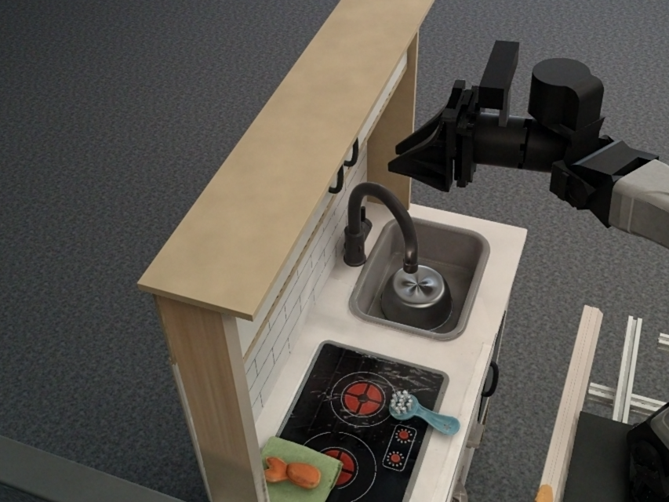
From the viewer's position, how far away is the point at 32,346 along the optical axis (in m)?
2.037

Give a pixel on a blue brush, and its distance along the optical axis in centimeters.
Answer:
(402, 405), 110.6 centimeters

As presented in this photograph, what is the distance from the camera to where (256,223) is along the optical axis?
0.768 m

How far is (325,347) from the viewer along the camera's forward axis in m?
1.200

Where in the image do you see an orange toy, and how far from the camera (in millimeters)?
(303, 478), 1023 millimeters

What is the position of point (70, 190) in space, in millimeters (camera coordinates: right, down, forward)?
(-799, -182, 2453)

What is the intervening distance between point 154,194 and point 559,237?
3.877ft

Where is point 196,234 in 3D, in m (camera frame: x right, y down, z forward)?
(-0.129, -0.016, 0.760)

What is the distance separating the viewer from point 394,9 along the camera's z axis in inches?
40.90

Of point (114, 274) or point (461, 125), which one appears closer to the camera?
point (461, 125)

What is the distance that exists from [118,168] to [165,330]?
6.032 feet

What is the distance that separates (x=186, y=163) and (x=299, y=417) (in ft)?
5.101

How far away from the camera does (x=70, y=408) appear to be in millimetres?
1904

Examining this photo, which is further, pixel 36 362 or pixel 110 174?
pixel 110 174

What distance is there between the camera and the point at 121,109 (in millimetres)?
2743

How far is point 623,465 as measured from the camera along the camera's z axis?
1.052 metres

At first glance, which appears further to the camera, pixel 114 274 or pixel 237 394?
pixel 114 274

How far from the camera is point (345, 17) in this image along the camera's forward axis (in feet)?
3.376

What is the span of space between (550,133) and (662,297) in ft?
4.566
